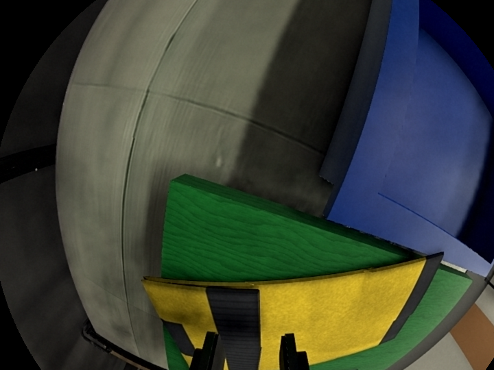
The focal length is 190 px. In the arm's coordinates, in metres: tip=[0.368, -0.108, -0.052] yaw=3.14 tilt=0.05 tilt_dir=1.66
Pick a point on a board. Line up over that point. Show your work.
Board: at (262, 229)
Going straight down, the gripper lands at: (252, 324)
Offset right in the image ≈ 0.008 m
Offset up in the image ≈ 0.069 m
Image right, in the arm's axes = (cos(yaw), sin(yaw)) = (cos(3.14), sin(3.14)) = (-1.000, 0.002)
Image up, in the arm's axes = (-sin(yaw), cos(yaw)) = (-0.002, -1.000)
Move = offset right × image right + offset up × image up = 0.008 × (-1.000, 0.002) + 0.069 × (-0.002, -1.000) = (-0.008, -0.069) m
Goal = tip + move = (0.368, -0.108) + (-0.008, -0.069) = (0.360, -0.177) m
Length of the move = √((-0.008)² + (-0.069)²) = 0.069 m
Lined up before the move (within 0.02 m)? 0.069 ≥ 0.02, so no
